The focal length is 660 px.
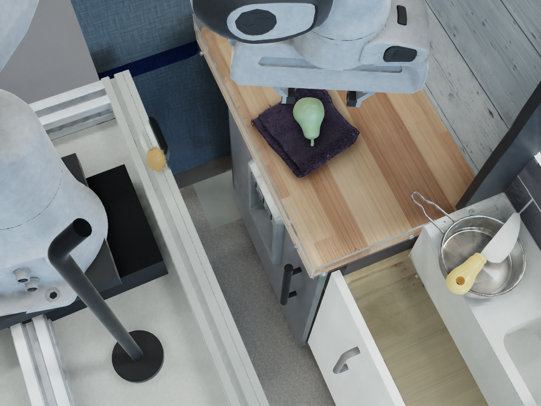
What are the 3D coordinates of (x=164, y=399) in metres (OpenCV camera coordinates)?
(-0.122, 0.227, 0.758)

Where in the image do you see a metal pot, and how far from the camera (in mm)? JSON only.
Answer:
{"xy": [451, 256], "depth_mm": 762}

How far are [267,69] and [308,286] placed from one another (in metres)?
0.371

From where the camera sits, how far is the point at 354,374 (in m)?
0.937

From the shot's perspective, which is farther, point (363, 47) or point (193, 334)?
point (193, 334)

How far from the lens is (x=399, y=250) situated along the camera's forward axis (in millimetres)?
855

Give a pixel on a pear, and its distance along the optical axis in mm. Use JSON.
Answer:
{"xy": [311, 111], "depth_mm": 804}

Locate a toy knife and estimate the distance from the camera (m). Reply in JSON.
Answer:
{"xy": [462, 273], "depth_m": 0.704}

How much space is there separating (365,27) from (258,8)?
11.3 cm

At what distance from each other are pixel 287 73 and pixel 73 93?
35.3 cm

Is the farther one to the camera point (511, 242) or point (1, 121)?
point (511, 242)

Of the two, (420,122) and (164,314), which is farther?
(420,122)

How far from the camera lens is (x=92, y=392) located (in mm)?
759

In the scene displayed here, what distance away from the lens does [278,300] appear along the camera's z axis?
1.288 metres

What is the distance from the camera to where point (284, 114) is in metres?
0.843

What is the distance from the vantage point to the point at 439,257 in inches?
29.66

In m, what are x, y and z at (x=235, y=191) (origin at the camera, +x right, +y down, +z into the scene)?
(-0.067, -0.022, 1.275)

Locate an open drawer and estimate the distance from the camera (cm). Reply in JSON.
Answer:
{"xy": [336, 353], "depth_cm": 100.8}

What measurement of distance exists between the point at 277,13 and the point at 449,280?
356mm

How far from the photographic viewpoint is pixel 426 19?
0.615 metres

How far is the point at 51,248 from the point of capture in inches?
17.29
